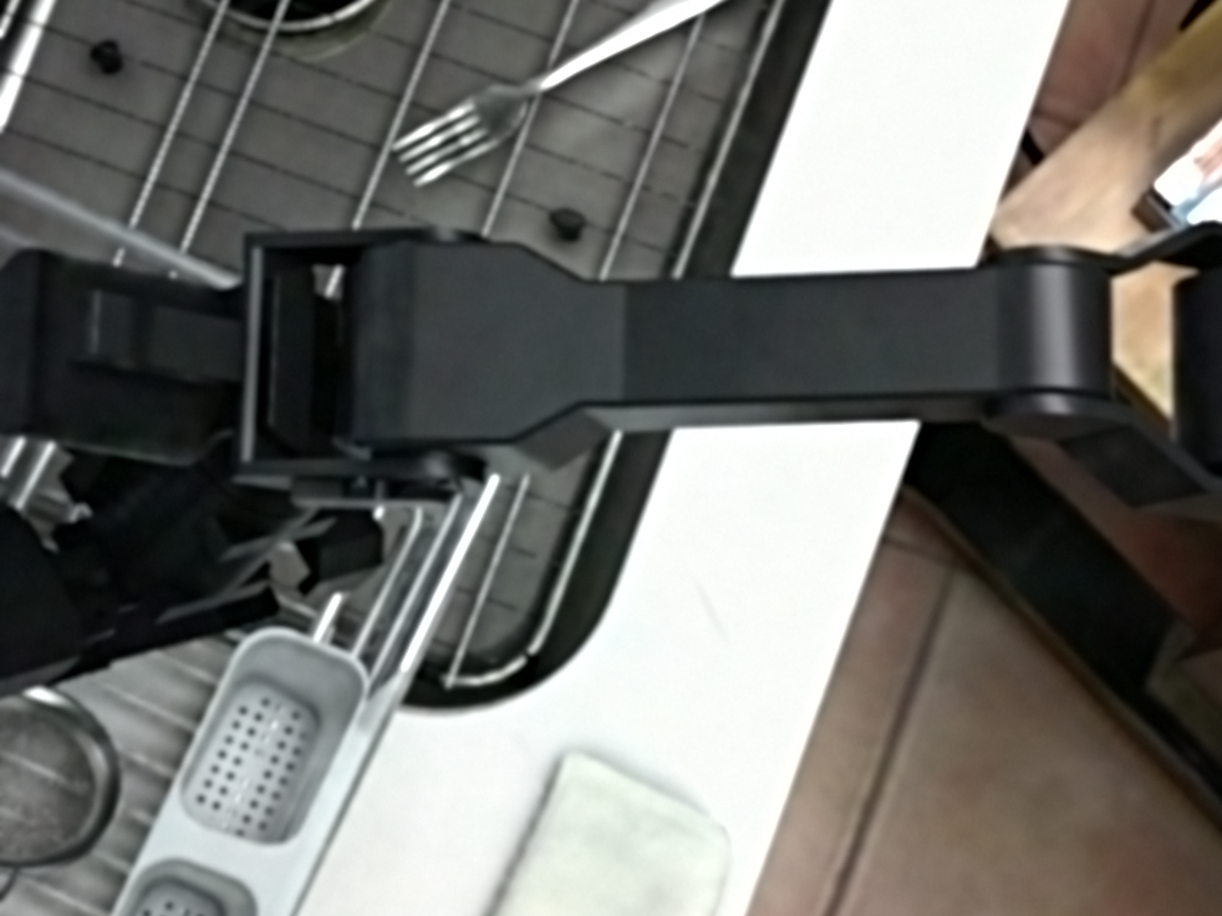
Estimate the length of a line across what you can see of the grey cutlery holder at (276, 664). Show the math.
Real size ≈ 5.4 cm
Edge pixels: (156, 822), (302, 890)
Size in pixels = √((302 − 156)² + (890 − 822)²) = 161 px
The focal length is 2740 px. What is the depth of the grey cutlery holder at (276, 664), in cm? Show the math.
Depth = focal length × real size ÷ size in pixels = 2740 × 5.4 ÷ 161 = 91.9 cm
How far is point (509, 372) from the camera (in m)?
0.799
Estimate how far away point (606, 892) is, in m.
1.025
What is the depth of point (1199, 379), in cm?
81.5
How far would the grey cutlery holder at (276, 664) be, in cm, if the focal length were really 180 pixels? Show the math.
Depth = focal length × real size ÷ size in pixels = 180 × 5.4 ÷ 161 = 6.0 cm
